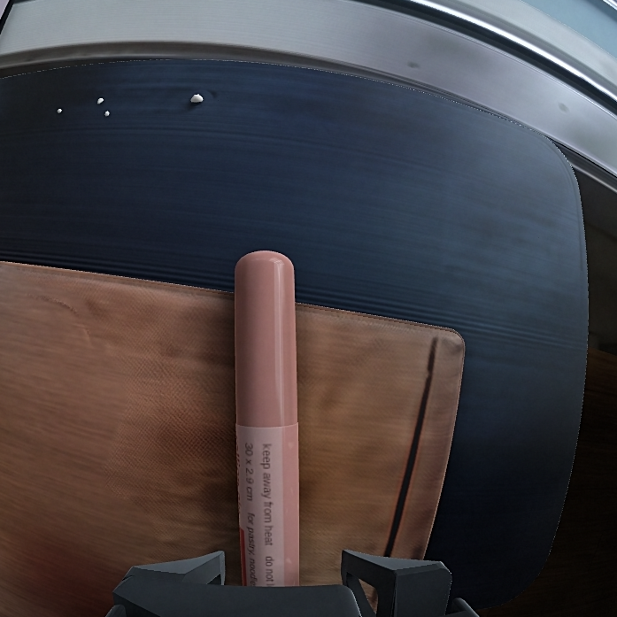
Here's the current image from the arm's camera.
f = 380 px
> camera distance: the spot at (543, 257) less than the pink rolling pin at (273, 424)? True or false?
False
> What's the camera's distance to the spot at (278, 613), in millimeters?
78 millimeters
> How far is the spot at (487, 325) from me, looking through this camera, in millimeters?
230 millimeters
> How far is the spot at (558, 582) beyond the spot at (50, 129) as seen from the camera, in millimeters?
655 millimeters
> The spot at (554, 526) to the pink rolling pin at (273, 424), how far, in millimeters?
241 millimeters
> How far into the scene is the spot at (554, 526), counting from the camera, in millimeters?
215 millimeters
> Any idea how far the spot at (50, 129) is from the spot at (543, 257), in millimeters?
382 millimeters
